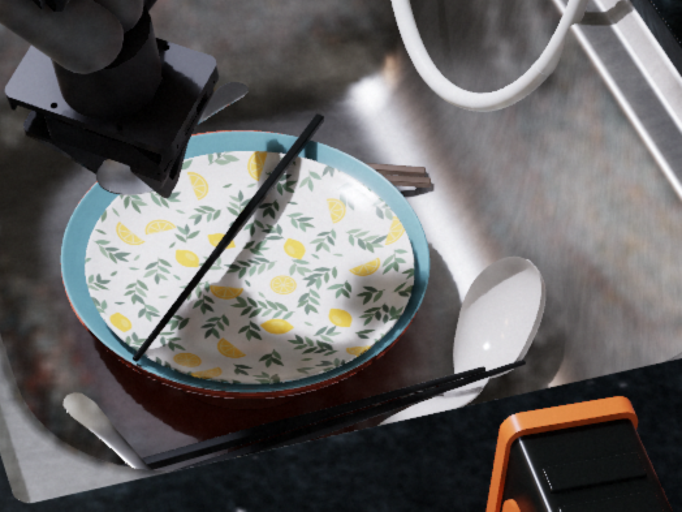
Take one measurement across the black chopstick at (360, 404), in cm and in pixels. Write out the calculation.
Physical size ≈ 20.5 cm
Endpoints: (147, 464), (485, 369)
Size in the image = sqrt((485 - 147)^2 + (464 - 369)^2) = 351 px
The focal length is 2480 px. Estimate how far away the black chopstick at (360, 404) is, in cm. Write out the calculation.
Distance = focal length * physical size / size in the image = 2480 * 20.5 / 351 = 144.8 cm
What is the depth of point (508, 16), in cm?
149.1
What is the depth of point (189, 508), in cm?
109.2
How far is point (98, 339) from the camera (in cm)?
145.5
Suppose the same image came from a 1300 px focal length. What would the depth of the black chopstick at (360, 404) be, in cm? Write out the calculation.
Distance = focal length * physical size / size in the image = 1300 * 20.5 / 351 = 75.9 cm
